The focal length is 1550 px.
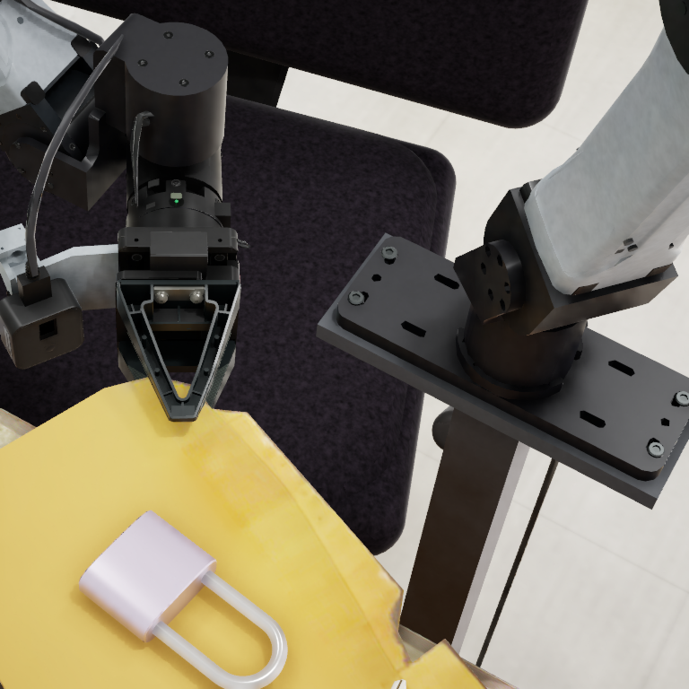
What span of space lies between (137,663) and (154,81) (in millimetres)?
310

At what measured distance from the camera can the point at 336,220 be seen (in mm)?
1422

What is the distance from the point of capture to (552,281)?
721 mm

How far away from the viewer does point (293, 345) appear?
1336 millimetres

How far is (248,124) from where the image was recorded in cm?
148.3

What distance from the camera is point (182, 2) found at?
1.430m

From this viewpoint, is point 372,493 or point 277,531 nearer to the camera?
point 277,531

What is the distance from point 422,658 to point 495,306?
0.178 m

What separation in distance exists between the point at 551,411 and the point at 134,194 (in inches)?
10.68

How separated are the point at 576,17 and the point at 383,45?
0.176 meters

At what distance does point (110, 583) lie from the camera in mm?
753

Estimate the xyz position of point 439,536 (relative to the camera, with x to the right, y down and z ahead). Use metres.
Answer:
(0.062, 0.125, 1.010)

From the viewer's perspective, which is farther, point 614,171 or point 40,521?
point 40,521

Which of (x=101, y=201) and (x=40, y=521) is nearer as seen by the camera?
(x=40, y=521)

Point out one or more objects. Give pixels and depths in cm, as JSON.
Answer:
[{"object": "padlock", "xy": [162, 560], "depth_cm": 76.2}]

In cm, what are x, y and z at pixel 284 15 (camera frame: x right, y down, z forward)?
(-5.5, -30.1, 142.0)

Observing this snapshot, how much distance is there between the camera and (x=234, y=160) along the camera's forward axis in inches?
57.22

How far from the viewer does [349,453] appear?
1.285m
